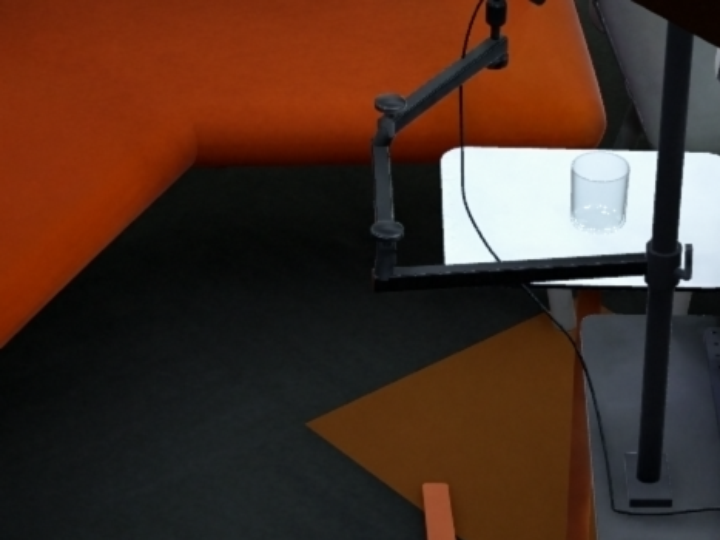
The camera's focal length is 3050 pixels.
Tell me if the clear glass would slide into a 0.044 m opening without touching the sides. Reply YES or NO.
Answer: NO
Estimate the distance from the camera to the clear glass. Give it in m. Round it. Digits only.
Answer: 4.2
